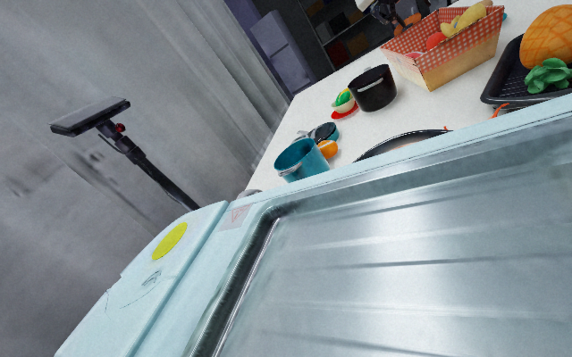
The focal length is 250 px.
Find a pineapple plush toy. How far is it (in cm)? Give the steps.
Location: (539, 42)
Edge pixels: (545, 10), (545, 88)
Size in the image = 88 - 10 = 78 px
Physical size ≈ 13.1 cm
Distance = focal length × physical size / size in the image = 250 × 13.1 / 78 = 42.0 cm
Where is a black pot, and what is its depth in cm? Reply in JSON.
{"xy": [373, 81], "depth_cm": 63.9}
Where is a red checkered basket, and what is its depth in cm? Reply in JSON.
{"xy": [437, 61], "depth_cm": 55.1}
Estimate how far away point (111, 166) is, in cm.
62.5
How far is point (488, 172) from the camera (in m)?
0.134
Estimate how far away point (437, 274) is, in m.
0.111
